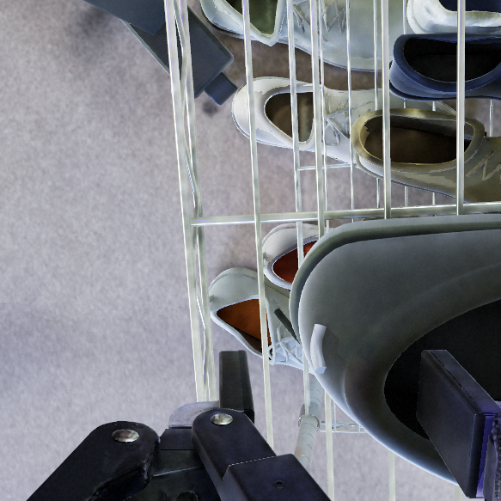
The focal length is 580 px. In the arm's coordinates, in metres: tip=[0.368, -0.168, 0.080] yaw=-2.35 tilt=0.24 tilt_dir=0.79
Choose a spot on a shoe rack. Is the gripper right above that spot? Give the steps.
Shoe rack: at (182, 19)
Spot straight below the gripper: (330, 366)
Error right in the picture: about -0.084 m
Error up in the picture: about 0.124 m
Picture right, in the arm's axes = (cos(yaw), sin(yaw)) = (cos(-2.35), sin(-2.35)) = (-0.703, -0.711)
Picture up, in the arm's axes = (-sin(yaw), cos(yaw)) = (0.711, -0.703)
Move = error right * picture right + error up * picture up = -0.084 * (-0.703, -0.711) + 0.124 * (0.711, -0.703) = (0.147, -0.027) m
Goal = tip + move = (0.368, -0.168) + (0.147, -0.027) = (0.515, -0.195) m
Distance to move = sqrt(0.147^2 + (-0.027)^2) = 0.149 m
Lined up (within 0.02 m)? 0.149 >= 0.02, so no
